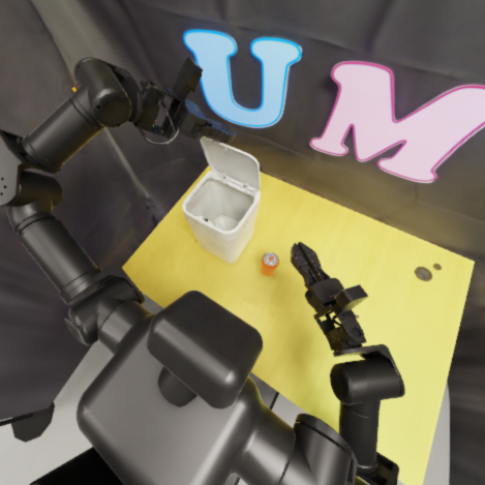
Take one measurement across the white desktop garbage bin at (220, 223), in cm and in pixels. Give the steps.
Physical span ≈ 24.1 cm
Opposite edges: (190, 192), (257, 211)
Span in the image = sqrt((257 - 190)^2 + (211 - 192)^2) = 70 px
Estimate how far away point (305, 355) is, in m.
0.827
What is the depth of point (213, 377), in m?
0.282
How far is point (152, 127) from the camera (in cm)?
56.3
